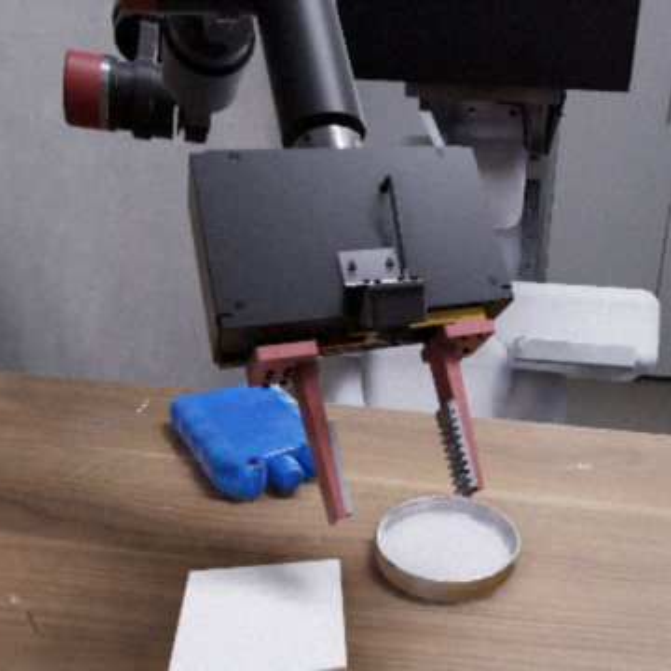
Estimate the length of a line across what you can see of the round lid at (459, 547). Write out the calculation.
Real span ≈ 8.7 cm
Endpoints: (376, 547), (520, 547)
Span in pixels = 520 - 376 = 144 px
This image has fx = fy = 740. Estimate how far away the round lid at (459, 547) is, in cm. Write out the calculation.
Depth = focal length × real span / span in pixels = 740 × 8.7 / 144 = 44.7 cm
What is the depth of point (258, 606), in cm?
31.3
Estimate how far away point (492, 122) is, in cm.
95.9
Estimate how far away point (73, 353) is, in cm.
139.9
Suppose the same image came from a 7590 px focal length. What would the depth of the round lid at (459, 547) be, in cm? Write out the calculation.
Depth = focal length × real span / span in pixels = 7590 × 8.7 / 144 = 458.6 cm
